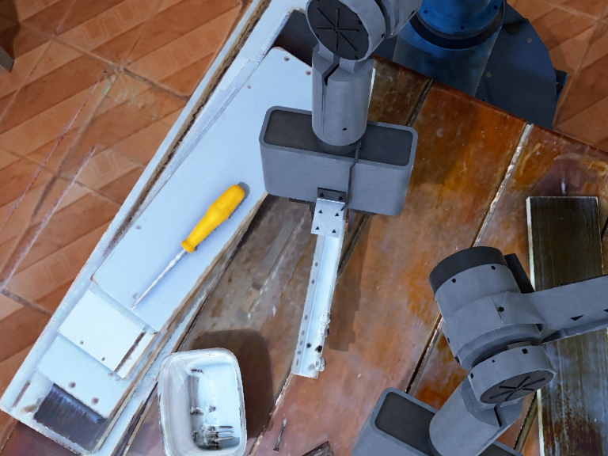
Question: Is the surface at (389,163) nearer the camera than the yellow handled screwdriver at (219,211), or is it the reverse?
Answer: surface at (389,163)

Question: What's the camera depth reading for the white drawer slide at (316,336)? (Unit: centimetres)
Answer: 72.5

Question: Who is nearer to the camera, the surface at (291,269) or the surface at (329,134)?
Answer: surface at (329,134)

